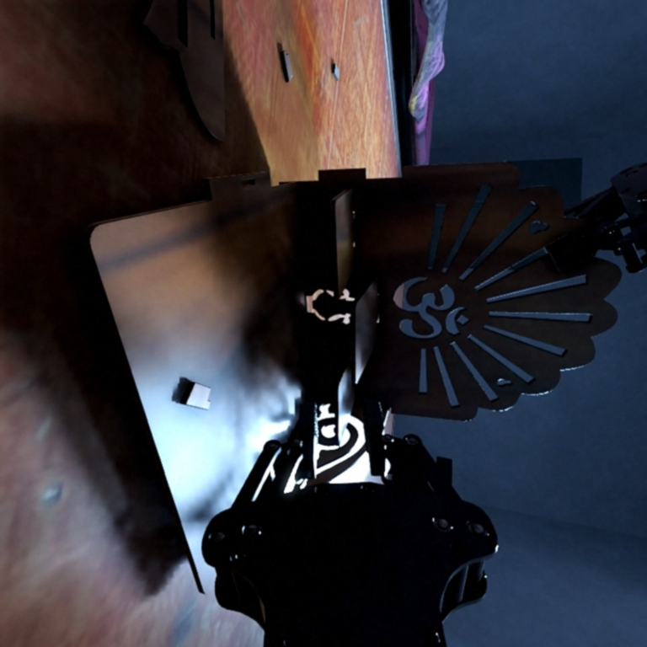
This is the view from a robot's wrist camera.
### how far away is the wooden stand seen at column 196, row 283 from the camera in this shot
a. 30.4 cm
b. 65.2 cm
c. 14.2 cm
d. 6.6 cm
c. 14.2 cm

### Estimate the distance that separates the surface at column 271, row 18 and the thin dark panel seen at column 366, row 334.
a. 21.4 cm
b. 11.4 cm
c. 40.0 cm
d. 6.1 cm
a. 21.4 cm

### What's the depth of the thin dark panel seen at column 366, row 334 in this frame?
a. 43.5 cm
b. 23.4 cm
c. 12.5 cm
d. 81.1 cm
b. 23.4 cm

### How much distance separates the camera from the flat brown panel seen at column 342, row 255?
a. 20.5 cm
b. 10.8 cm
a. 20.5 cm

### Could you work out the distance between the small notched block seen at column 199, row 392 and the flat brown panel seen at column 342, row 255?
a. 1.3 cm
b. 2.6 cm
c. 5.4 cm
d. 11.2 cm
d. 11.2 cm

